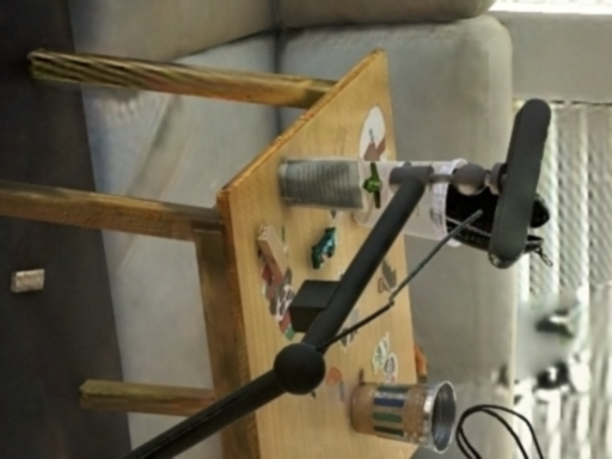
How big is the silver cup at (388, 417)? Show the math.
Real span ≈ 14.6 cm
Endpoints: (350, 417), (456, 417)
Span in pixels = 456 − 350 = 106 px
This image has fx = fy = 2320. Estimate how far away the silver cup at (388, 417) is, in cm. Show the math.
Distance from the camera = focal length × real span ÷ span in pixels = 2320 × 14.6 ÷ 106 = 319.5 cm
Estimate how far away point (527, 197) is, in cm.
228.9
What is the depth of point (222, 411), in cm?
209.8
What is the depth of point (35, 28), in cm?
333.0
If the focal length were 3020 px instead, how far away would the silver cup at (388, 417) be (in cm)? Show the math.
Distance from the camera = focal length × real span ÷ span in pixels = 3020 × 14.6 ÷ 106 = 416.0 cm
